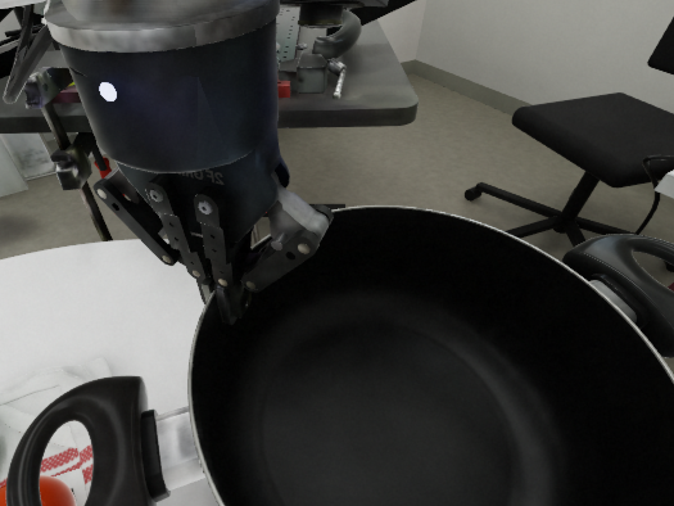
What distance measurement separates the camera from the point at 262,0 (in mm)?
120

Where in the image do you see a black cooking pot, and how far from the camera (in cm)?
(452, 423), 28.6 cm

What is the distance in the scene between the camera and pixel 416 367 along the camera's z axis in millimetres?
314

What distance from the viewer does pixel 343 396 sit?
28.8 cm

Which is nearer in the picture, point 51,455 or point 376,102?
point 51,455

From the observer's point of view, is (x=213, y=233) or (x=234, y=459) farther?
(x=234, y=459)

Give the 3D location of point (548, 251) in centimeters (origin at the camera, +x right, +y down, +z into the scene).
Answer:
(79.6, -0.3, 163.7)

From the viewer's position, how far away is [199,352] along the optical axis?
19.9 cm

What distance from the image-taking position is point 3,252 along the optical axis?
1.41 m

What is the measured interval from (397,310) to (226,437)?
0.582ft

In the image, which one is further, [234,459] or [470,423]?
[470,423]

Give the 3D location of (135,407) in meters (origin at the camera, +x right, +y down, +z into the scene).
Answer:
(-0.095, 0.072, 0.163)

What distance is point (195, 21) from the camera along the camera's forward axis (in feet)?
0.34

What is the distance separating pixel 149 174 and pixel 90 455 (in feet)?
0.68

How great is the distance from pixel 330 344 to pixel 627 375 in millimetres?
183

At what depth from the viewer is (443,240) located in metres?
0.30

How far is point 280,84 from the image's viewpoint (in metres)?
0.43
